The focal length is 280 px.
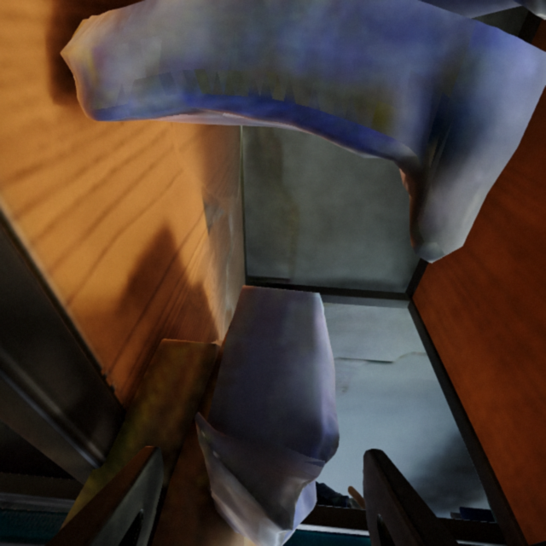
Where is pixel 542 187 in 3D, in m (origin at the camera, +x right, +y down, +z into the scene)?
(0.235, -0.075, 0.245)

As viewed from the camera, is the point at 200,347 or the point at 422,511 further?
the point at 200,347

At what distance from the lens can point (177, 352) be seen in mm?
144

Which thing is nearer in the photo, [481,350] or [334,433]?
[334,433]

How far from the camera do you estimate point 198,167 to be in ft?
0.636

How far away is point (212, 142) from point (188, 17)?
0.584 ft

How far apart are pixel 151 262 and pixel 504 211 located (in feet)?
1.100

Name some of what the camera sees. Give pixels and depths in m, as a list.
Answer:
- bluish-purple clothes pack [266,442]: 0.078 m

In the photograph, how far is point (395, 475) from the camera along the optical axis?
0.246 feet

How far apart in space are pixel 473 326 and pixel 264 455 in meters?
0.340

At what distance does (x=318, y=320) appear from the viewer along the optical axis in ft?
0.346

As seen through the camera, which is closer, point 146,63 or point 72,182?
point 146,63

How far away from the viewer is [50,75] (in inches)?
2.86

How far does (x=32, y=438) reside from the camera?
3.43 inches

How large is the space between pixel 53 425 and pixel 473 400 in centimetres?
38.1

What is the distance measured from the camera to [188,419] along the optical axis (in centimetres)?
11.9

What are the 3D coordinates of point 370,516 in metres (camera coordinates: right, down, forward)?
(0.028, 0.070, 0.081)

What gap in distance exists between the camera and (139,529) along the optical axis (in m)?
0.074
